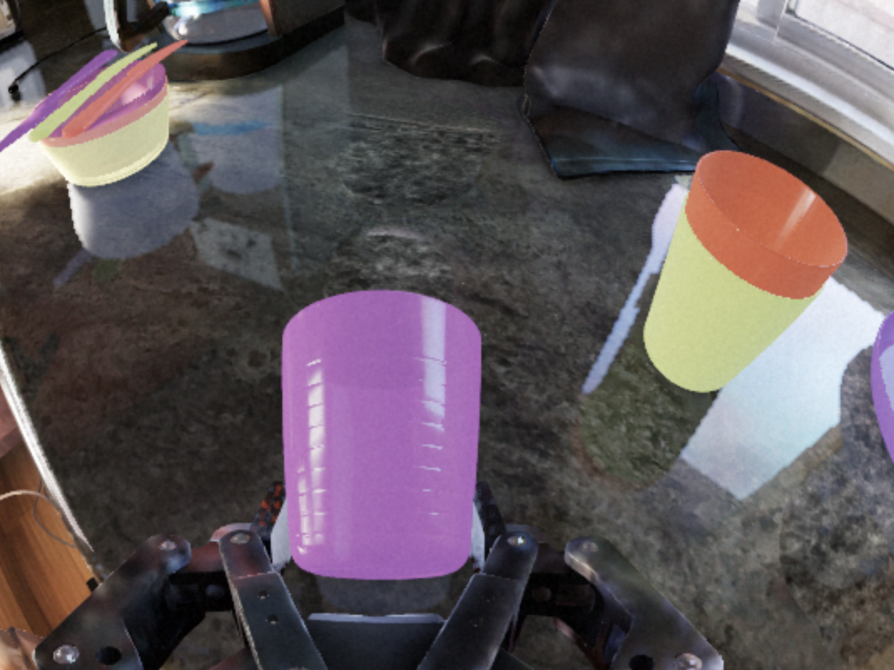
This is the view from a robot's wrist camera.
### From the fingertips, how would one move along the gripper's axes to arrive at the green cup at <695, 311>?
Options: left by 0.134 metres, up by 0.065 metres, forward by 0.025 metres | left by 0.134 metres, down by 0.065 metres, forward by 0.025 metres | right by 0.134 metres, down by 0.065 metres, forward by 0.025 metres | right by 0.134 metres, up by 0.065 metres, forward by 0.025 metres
right by 0.134 metres, up by 0.065 metres, forward by 0.025 metres

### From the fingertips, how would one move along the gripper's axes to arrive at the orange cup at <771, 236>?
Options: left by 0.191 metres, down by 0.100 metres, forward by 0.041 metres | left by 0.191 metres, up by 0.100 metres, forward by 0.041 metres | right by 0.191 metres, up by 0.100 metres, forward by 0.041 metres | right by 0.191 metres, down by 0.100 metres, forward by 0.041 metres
right by 0.191 metres, up by 0.100 metres, forward by 0.041 metres

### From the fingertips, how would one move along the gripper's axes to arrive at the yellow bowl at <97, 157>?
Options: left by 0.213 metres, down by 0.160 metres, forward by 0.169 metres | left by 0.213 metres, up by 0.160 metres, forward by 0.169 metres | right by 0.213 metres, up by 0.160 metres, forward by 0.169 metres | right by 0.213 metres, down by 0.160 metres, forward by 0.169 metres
left by 0.213 metres, up by 0.160 metres, forward by 0.169 metres

